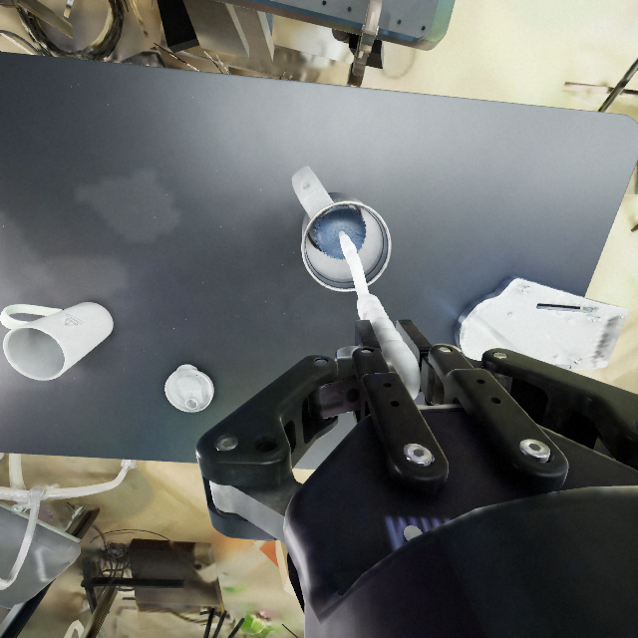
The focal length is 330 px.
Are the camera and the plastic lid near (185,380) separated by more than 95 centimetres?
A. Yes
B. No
B

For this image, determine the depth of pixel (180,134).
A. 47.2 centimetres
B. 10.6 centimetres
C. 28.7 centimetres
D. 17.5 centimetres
A

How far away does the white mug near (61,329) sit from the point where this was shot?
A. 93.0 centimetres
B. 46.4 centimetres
B

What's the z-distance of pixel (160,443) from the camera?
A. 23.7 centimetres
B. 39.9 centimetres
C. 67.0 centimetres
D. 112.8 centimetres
C

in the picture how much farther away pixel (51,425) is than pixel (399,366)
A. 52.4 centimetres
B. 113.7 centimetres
A

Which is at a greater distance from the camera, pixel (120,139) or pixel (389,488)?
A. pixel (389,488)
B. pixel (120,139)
B

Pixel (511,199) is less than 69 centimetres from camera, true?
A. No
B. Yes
B

